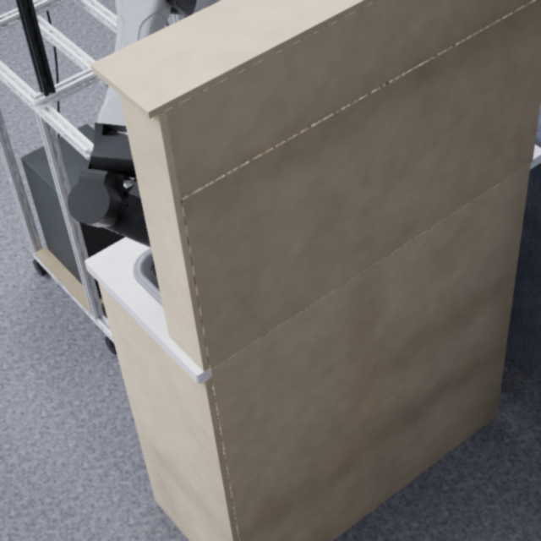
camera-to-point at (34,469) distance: 213cm
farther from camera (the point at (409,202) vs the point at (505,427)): the point at (505,427)
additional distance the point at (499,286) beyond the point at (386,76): 50cm
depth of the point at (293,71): 124cm
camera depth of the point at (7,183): 272cm
